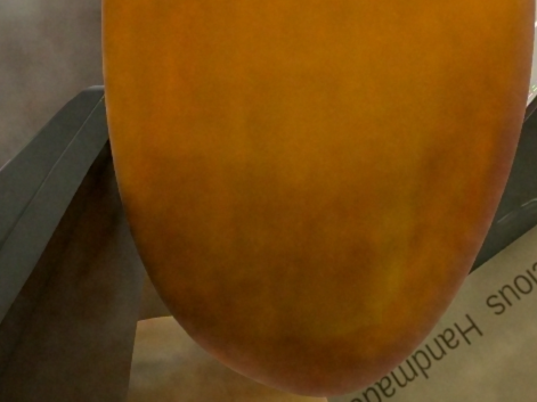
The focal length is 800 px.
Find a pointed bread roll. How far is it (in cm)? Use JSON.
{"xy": [297, 13], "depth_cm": 7.4}
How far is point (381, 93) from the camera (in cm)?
8.0
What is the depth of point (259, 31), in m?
0.075
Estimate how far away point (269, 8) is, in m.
0.074
